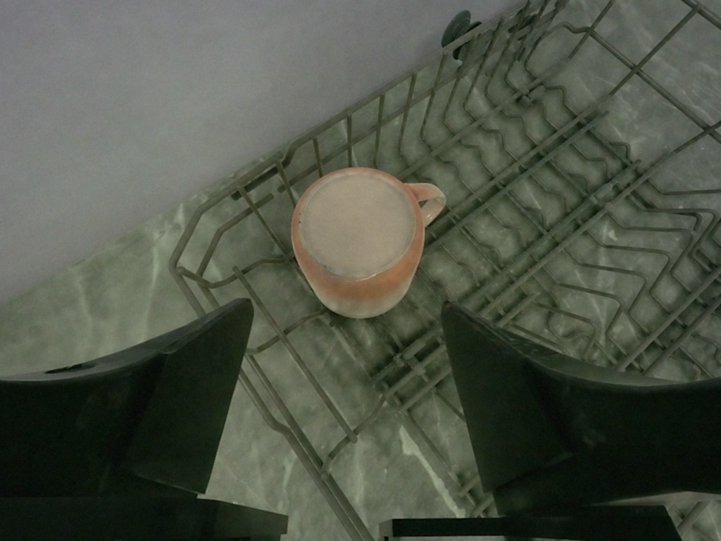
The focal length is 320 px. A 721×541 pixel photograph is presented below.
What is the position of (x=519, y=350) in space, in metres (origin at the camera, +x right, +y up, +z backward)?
(0.045, -0.023, -0.092)

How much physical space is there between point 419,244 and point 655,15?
0.45m

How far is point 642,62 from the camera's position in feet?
0.96

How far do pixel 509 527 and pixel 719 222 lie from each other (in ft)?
1.22

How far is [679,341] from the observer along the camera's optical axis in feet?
0.87

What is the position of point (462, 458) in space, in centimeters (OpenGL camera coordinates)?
(7.9, -14.7, -25.2)

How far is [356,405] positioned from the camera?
26.1 cm

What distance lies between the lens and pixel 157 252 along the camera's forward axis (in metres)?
0.29

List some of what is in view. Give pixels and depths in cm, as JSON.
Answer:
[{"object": "dark wire dish rack", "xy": [467, 46], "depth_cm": 24.8}]

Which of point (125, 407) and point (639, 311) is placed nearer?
point (125, 407)

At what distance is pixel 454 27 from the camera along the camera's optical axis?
0.25 metres

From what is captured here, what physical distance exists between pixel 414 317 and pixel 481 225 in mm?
108

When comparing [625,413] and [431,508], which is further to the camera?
[431,508]

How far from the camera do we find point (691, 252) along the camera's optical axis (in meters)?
0.29

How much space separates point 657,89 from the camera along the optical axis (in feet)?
0.98

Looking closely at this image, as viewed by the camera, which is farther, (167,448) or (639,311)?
(639,311)

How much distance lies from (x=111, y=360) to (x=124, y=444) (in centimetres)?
2.0

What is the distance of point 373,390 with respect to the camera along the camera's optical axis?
264mm
